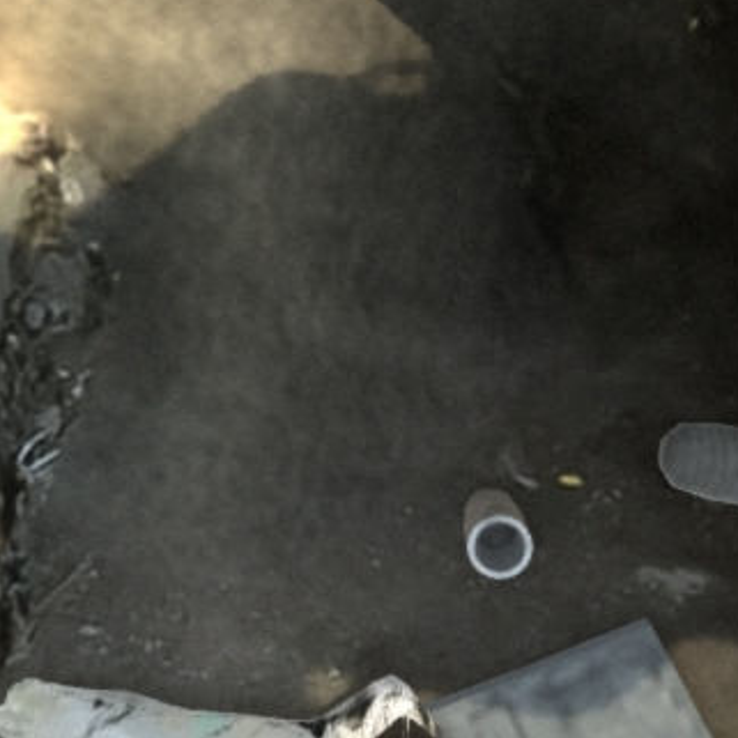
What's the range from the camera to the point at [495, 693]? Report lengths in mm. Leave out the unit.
352
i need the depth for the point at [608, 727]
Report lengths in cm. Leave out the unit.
35.1
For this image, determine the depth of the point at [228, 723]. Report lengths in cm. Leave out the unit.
36.0
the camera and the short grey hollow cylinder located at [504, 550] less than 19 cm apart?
no
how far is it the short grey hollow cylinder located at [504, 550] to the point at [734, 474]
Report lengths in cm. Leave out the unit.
10.2
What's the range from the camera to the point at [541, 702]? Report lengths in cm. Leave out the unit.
35.1
